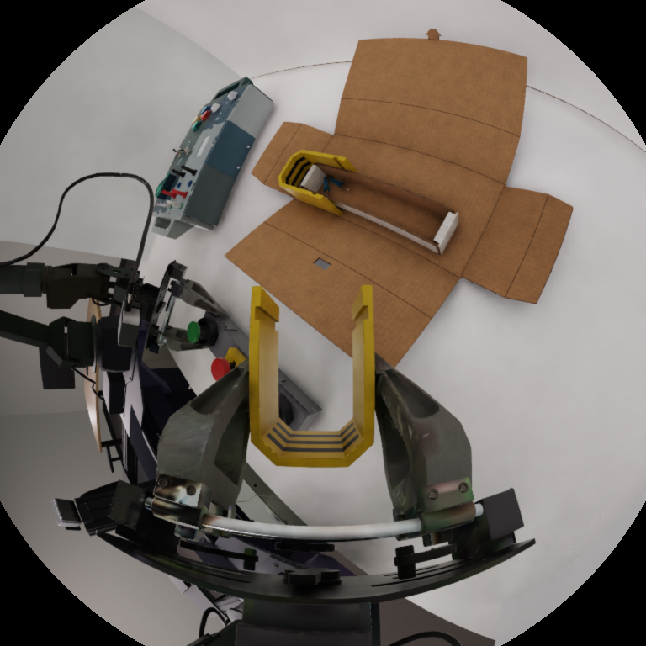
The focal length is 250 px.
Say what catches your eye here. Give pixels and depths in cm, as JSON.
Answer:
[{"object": "tray", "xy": [422, 225], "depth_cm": 24.5}]

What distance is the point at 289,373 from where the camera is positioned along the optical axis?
332mm

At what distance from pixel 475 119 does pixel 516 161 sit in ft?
0.219

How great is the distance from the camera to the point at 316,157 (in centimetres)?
27.3

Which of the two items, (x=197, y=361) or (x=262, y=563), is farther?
(x=197, y=361)

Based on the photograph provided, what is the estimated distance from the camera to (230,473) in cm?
10.0

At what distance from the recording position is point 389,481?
9.9 centimetres

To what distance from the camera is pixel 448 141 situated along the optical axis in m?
0.217

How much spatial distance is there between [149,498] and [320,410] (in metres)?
0.251

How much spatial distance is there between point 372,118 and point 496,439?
0.417 meters

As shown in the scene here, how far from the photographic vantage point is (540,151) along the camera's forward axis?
169mm

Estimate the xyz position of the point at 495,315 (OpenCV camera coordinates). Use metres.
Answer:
(0.168, -0.008, 0.210)

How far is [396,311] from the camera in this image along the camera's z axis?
0.224 metres

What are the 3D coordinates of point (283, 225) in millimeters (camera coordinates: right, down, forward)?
(-53, -128, 315)

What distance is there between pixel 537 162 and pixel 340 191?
10.04 inches

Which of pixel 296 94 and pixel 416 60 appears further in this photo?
pixel 296 94

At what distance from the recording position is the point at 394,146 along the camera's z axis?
0.865ft

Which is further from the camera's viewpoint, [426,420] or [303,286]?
[303,286]
